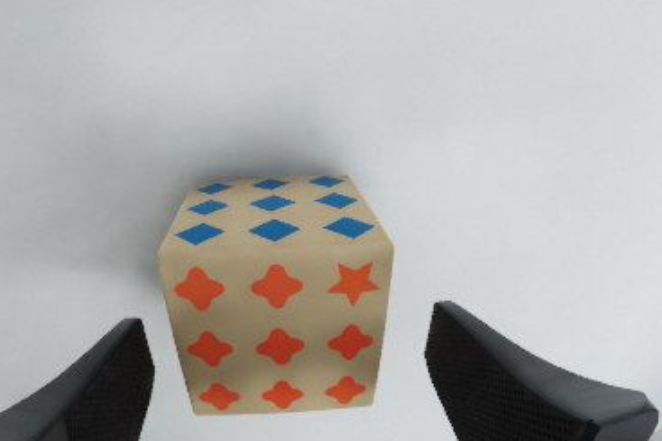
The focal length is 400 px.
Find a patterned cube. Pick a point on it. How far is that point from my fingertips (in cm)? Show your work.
Where the fingertips would meet: at (289, 336), depth ≈ 11.9 cm
Patterned cube: at (297, 261), depth ≈ 9.1 cm
Ahead = object depth - fingertip depth = 9.1 - 11.9 = -2.8 cm
Right of the fingertips ≈ 0.3 cm
Down from the fingertips ≈ -2.1 cm
Straight-line distance = sqrt(ahead^2 + right^2 + down^2) = sqrt((-2.8)^2 + 0.3^2 + (-2.1)^2) = 3.5 cm
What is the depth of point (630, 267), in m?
0.178
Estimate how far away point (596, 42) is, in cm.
11.7
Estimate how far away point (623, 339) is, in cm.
20.8
